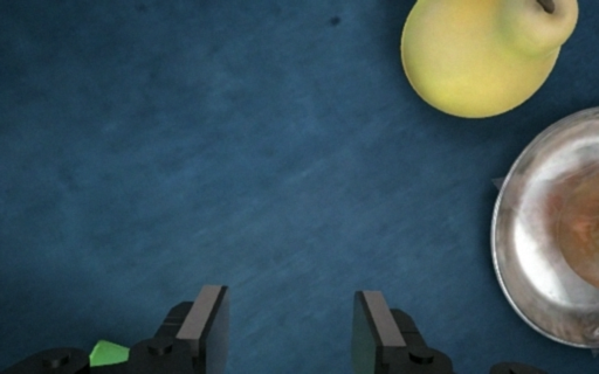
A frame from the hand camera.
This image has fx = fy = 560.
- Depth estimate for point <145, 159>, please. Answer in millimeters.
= 288
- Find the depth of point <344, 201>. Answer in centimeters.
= 31
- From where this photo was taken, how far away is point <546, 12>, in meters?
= 0.22
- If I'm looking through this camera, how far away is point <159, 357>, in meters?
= 0.11
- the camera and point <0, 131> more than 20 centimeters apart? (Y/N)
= Y
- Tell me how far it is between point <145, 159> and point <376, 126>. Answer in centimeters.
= 12
